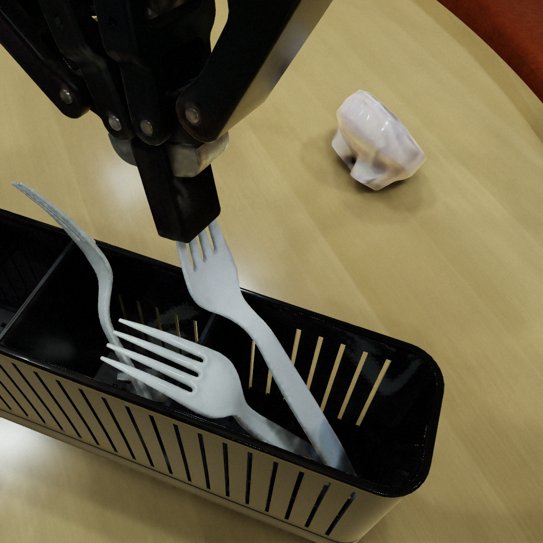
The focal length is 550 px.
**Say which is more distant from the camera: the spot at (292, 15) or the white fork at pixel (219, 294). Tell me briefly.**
The white fork at pixel (219, 294) is further away.

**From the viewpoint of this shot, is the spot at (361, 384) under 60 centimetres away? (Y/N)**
Y

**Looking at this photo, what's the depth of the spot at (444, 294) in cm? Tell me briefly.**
Roughly 38.3 centimetres.

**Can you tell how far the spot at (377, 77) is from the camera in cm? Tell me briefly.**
It's about 54.2 centimetres away.

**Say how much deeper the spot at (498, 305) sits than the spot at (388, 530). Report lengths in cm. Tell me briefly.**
Something like 9.5 centimetres.

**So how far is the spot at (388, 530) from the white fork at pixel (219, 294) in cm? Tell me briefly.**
Just about 16.4 centimetres.

